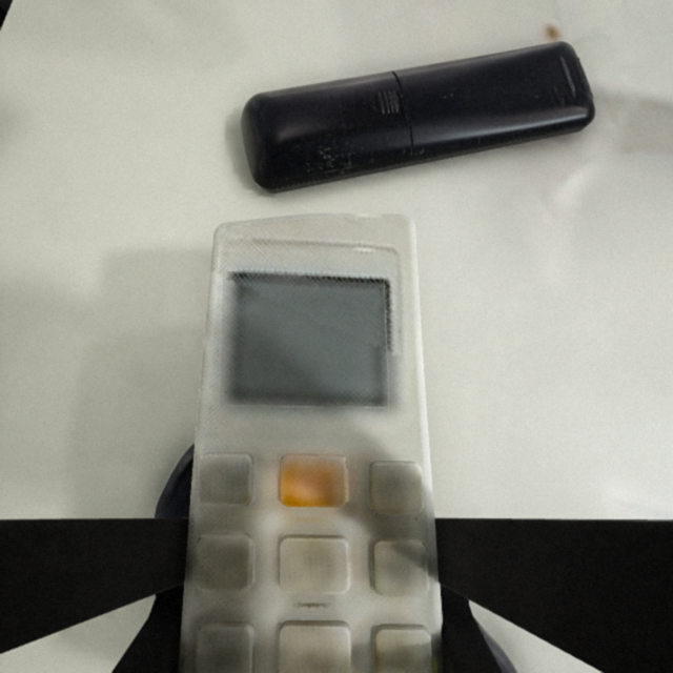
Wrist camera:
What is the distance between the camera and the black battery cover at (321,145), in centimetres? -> 11.9
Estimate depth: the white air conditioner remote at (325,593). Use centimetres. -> 5.4
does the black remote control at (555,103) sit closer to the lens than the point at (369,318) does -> No.
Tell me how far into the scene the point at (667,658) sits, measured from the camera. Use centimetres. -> 2.0
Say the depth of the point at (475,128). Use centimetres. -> 12.5
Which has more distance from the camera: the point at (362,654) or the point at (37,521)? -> point at (362,654)
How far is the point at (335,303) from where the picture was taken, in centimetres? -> 6.1
